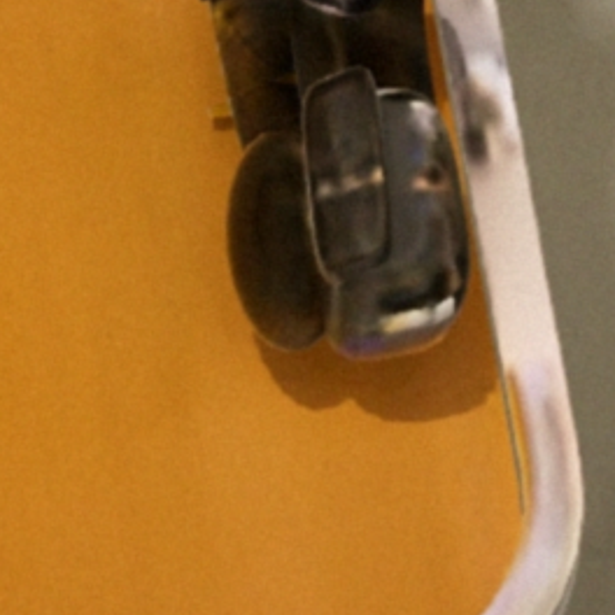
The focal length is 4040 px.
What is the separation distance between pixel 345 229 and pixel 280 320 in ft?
0.085

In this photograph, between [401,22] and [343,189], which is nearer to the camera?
[343,189]

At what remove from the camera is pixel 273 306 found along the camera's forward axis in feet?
2.424

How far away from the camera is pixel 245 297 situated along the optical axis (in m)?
0.743

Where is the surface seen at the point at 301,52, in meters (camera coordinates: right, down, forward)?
(-0.001, -0.048, 0.765)

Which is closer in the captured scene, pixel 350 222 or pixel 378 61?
pixel 350 222

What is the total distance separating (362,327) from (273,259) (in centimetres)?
2.2

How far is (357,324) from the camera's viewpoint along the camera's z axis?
2.397 feet

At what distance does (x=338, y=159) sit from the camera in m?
0.725

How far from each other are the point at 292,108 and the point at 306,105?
3.6 centimetres

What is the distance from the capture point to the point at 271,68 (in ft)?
2.523

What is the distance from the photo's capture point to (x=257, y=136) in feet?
2.510

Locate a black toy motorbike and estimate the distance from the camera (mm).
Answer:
(315, 105), 729 mm

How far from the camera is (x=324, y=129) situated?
2.387ft

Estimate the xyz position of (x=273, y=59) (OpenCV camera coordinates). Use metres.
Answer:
(-0.006, -0.047, 0.770)

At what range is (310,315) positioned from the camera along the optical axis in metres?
0.738
